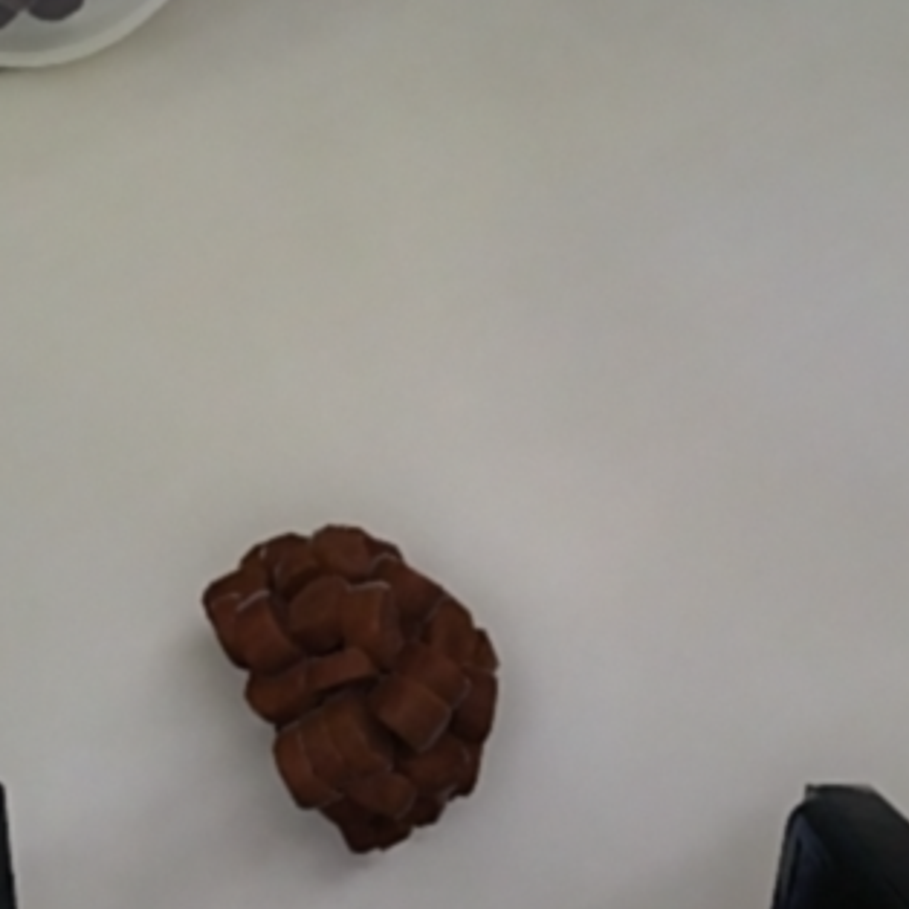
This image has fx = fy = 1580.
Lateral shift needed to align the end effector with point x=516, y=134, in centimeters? Right 1.8 cm.
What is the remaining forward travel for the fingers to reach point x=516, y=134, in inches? About 3.3 in.
